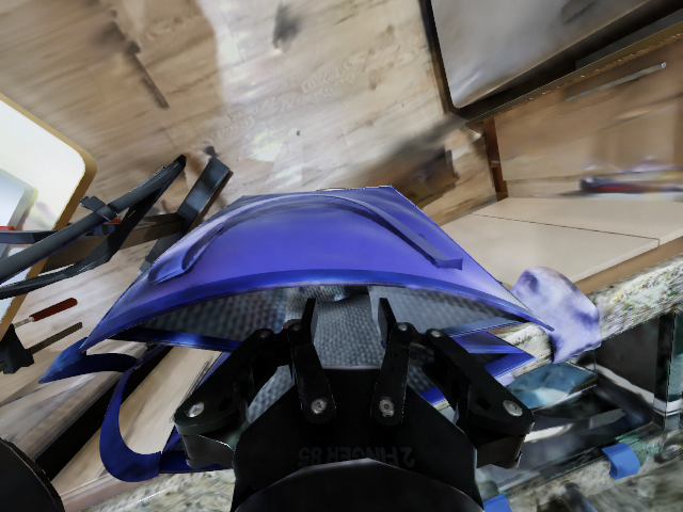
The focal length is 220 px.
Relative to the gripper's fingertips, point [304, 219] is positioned 4.5 cm to the left, 6.0 cm up and 8.1 cm forward.
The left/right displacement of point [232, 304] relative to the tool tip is 10.1 cm to the left.
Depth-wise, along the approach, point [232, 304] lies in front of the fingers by 1.0 cm.
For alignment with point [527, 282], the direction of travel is right.
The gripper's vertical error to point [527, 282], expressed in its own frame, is 8.5 cm down.
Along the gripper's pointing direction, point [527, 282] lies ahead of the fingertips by 23.0 cm.
